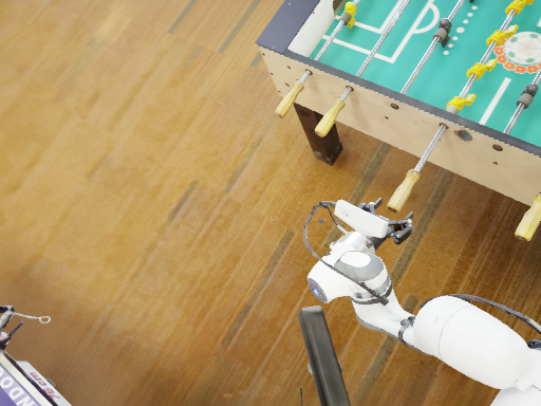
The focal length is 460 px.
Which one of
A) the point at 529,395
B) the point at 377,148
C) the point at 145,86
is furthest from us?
the point at 145,86

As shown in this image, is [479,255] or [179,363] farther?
[179,363]

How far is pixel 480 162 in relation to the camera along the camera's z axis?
1322 millimetres

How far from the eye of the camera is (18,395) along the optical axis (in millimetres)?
1380

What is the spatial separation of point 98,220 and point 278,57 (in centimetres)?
148.0

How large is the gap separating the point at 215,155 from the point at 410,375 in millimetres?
1397

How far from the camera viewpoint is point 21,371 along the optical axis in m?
1.419

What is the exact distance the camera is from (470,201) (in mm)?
1985

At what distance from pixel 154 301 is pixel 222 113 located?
1.051m

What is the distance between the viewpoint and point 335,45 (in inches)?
60.87

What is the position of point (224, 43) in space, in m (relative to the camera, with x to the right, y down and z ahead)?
(-0.269, -0.930, 2.675)

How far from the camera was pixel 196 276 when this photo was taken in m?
2.201

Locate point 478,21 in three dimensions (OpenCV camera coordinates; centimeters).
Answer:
(65.1, -56.8, 143.5)

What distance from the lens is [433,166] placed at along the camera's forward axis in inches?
82.03

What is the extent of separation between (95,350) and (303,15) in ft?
5.826

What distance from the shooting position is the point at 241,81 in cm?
254.4

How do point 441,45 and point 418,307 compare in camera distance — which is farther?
point 418,307
